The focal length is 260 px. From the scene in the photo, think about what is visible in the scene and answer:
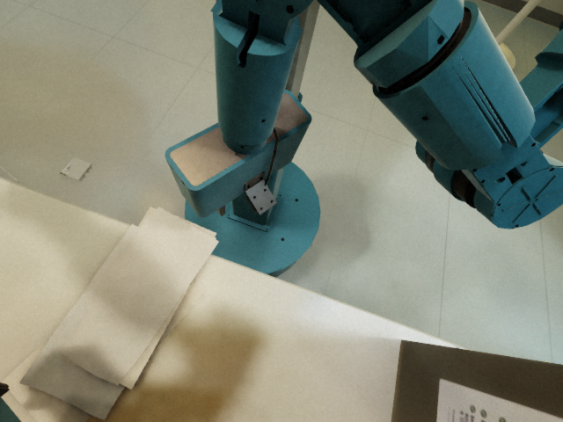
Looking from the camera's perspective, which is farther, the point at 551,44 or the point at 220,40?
the point at 551,44

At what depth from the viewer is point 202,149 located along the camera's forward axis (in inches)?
8.91

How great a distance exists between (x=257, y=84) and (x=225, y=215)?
90.8 cm

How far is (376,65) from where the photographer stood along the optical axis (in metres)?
0.154

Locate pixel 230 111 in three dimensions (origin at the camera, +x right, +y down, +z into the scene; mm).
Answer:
(-36, -70, 179)

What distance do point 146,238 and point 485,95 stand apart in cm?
38.9

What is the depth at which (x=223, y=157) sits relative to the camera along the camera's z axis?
0.228 metres

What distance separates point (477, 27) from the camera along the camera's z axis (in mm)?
138

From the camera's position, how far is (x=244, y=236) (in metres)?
1.007

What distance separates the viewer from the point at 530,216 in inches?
10.04

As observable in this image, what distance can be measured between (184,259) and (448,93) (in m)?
0.339

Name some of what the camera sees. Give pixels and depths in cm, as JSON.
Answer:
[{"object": "white paper towel", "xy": [146, 286], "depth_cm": 33.5}]

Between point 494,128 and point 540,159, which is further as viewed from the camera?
point 540,159

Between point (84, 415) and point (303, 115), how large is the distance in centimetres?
40.4

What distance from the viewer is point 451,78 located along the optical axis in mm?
147

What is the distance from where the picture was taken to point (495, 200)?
237 millimetres

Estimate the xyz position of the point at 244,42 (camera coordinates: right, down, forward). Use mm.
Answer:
(-20, -91, 139)

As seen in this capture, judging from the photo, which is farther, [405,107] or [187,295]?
[187,295]
